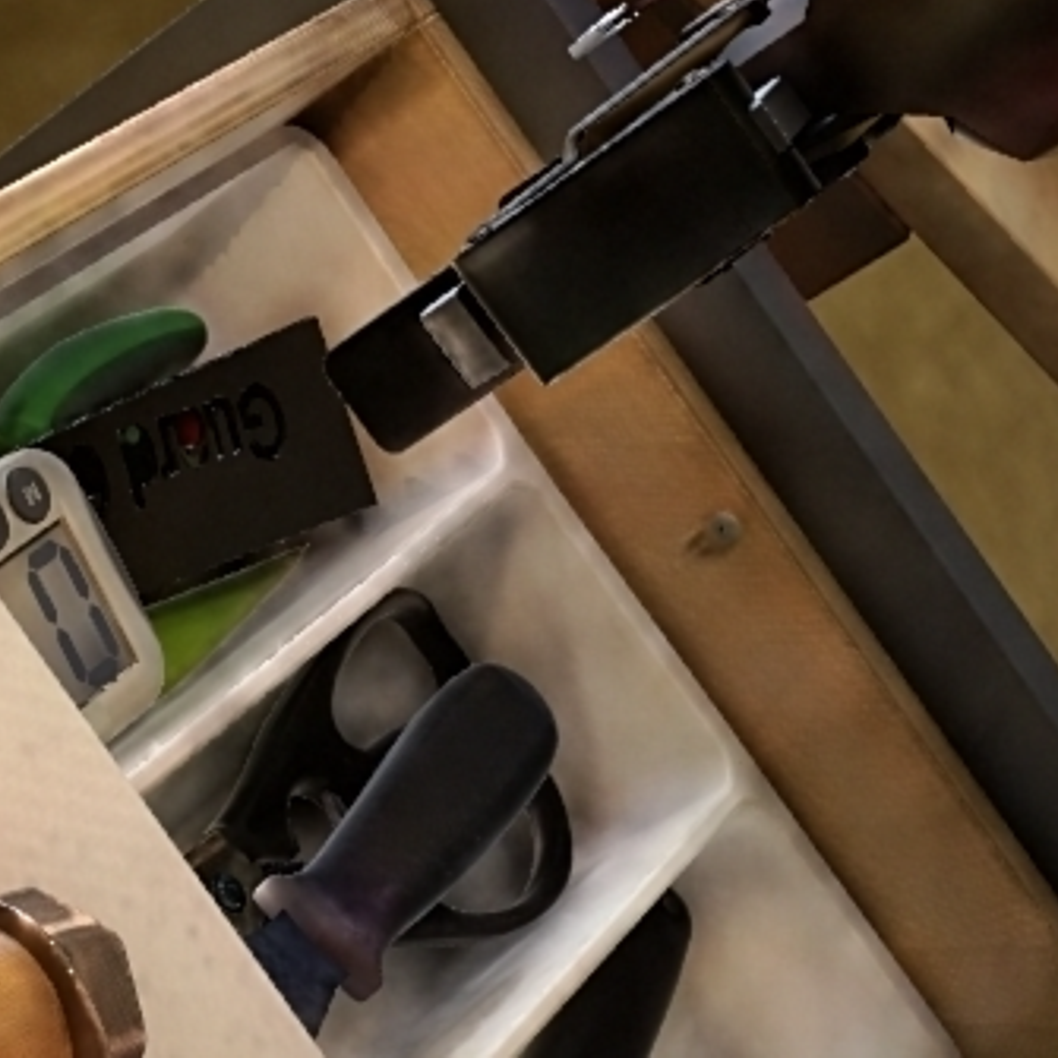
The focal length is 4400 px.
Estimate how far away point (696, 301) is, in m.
1.02
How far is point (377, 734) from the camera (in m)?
1.01
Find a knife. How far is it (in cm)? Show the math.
Pixel: (405, 806)
Opposite edges: (356, 802), (451, 889)
Size in the image = √((451 - 356)² + (889 - 802)²) = 129 px
Physical size ≈ 2.7 cm
Distance from the camera = focal length · physical size / size in the image = 4400 · 2.7 / 129 = 92.1 cm
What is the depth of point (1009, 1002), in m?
1.03
